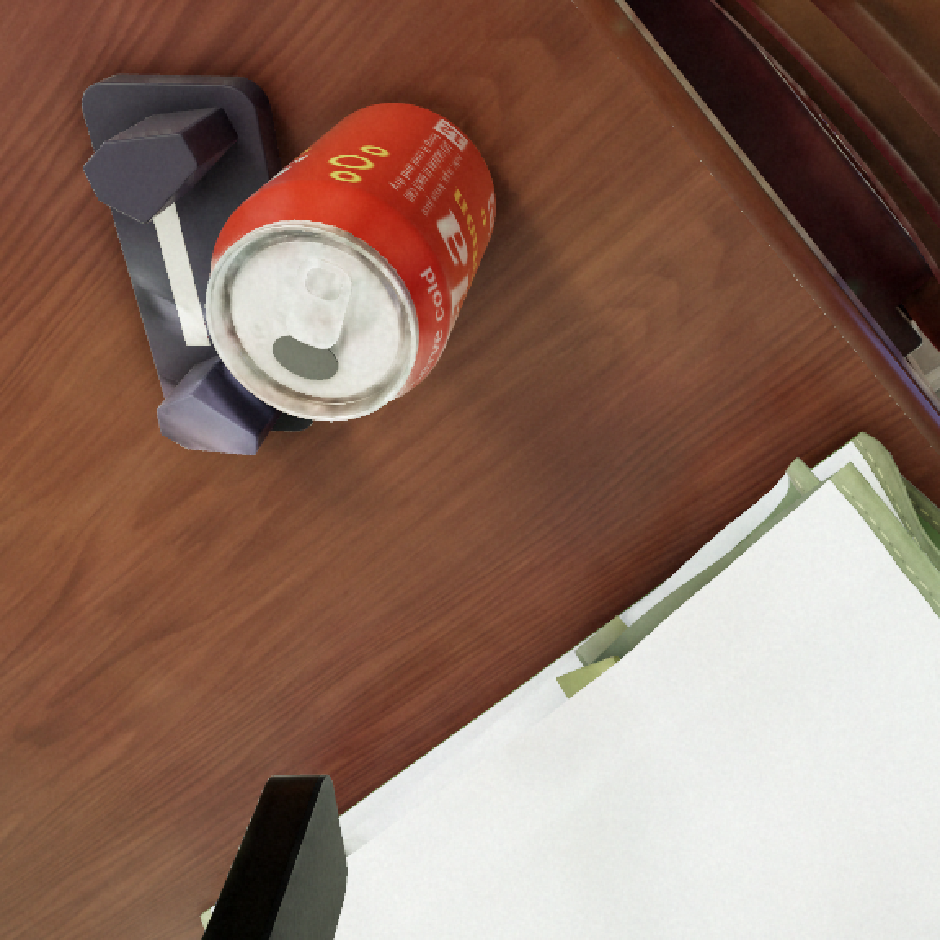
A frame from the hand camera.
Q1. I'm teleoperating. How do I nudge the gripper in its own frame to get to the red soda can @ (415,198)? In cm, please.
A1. The end effector reaches the red soda can @ (415,198) with its fingertips after moving 5.9 centimetres left, 3.9 centimetres up and 16.3 centimetres forward.

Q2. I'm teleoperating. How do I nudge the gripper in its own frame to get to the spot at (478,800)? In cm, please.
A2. The hand-frame displacement from the fingertips to the spot at (478,800) is 6.4 centimetres left, 23.8 centimetres down and 19.5 centimetres forward.

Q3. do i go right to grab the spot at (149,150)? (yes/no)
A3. No

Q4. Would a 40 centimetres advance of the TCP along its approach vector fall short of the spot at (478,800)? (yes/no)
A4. No

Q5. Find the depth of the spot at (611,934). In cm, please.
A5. The distance from the camera to the spot at (611,934) is 40.8 centimetres.

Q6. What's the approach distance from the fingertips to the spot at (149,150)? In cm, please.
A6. For the fingertips to be even with the spot at (149,150), the arm must advance 20.8 centimetres.

